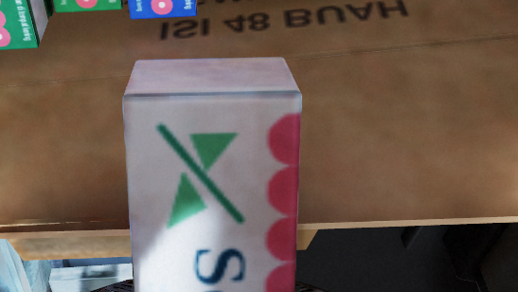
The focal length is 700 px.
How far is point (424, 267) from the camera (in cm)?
115.5
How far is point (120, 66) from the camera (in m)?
0.430
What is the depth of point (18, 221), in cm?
33.7
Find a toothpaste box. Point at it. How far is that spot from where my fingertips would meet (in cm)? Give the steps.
Where the fingertips would meet: pixel (210, 289), depth ~ 21.6 cm
Toothpaste box: pixel (242, 192), depth ~ 17.6 cm
Forward = object depth - fingertip depth = 17.6 - 21.6 = -4.0 cm
Right of the fingertips ~ 0.9 cm
Down from the fingertips ~ -3.3 cm
Straight-line distance = sqrt(forward**2 + right**2 + down**2) = sqrt((-4.0)**2 + 0.9**2 + (-3.3)**2) = 5.3 cm
